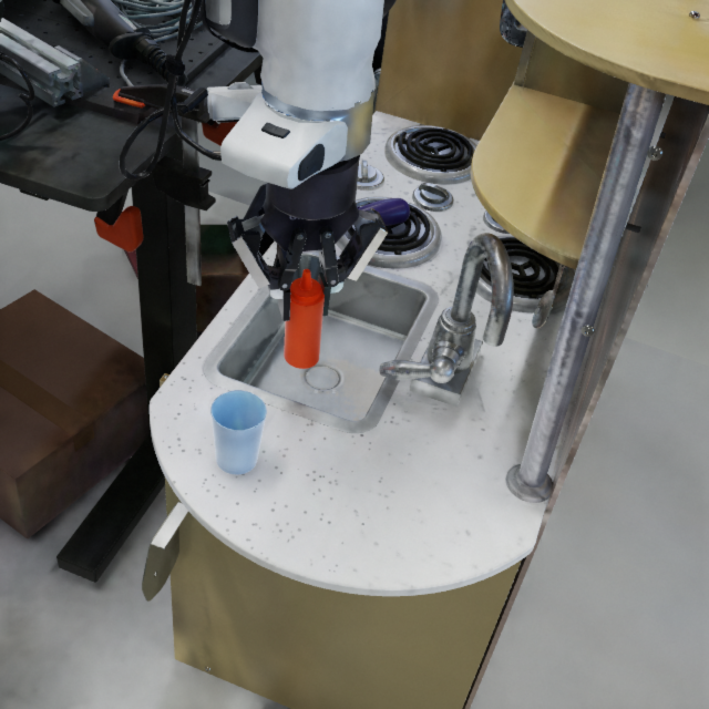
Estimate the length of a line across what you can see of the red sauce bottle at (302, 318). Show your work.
Actual size ≈ 3.0 cm
Edges: (290, 317), (322, 320)
Apparent size = √((322 − 290)² + (320 − 317)²) = 32 px
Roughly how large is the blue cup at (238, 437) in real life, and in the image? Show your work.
Actual size ≈ 7.6 cm
Edges: (238, 389), (238, 473)
Apparent size = 473 − 389 = 84 px
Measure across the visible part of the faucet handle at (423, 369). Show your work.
Actual size ≈ 7.0 cm
Edges: (390, 378), (459, 360)
Apparent size = √((459 − 390)² + (378 − 360)²) = 71 px
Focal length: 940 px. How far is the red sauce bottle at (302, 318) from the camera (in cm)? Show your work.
Distance = focal length × actual size / apparent size = 940 × 3.0 / 32 = 88.1 cm
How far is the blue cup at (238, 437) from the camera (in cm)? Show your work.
Distance = focal length × actual size / apparent size = 940 × 7.6 / 84 = 85.0 cm
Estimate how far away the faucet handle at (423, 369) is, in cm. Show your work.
Distance = focal length × actual size / apparent size = 940 × 7.0 / 71 = 92.7 cm
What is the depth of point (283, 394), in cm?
102.5
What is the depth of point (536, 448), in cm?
83.4
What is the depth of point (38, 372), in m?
1.484
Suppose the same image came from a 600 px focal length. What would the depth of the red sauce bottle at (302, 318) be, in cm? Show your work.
Distance = focal length × actual size / apparent size = 600 × 3.0 / 32 = 56.2 cm
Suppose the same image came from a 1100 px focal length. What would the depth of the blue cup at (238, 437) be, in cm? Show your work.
Distance = focal length × actual size / apparent size = 1100 × 7.6 / 84 = 99.5 cm
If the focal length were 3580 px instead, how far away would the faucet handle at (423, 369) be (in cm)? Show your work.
Distance = focal length × actual size / apparent size = 3580 × 7.0 / 71 = 353.0 cm
